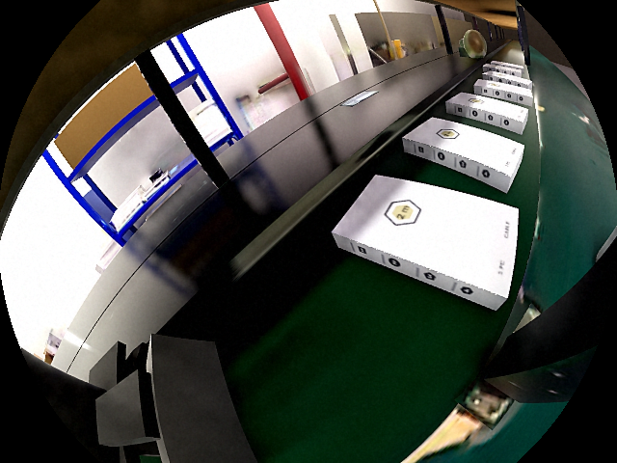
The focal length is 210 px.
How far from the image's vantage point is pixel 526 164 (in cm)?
20.3

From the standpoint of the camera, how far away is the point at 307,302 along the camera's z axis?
22.4 cm

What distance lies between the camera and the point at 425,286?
18.2cm

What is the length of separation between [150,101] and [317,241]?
162.2cm

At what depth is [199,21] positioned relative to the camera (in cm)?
30.2

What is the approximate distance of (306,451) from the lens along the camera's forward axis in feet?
0.379

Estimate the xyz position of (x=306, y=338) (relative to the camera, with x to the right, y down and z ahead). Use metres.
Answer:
(-0.002, 0.106, 0.196)

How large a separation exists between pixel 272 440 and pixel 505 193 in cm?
39.2

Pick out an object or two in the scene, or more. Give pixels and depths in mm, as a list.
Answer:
- disc [468,51]: 761 mm
- white box [451,149]: 249 mm

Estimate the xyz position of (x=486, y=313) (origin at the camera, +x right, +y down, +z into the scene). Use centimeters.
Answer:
(16.1, 7.4, 13.6)

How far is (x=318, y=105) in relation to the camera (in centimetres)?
73.2

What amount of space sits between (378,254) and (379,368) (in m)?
0.110

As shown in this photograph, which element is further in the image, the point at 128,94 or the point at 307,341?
the point at 128,94

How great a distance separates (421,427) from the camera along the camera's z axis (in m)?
0.100

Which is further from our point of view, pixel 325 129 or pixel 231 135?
pixel 231 135

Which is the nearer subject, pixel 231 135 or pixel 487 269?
pixel 487 269

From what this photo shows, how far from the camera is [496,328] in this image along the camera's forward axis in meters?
0.123

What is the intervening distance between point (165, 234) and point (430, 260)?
606 mm
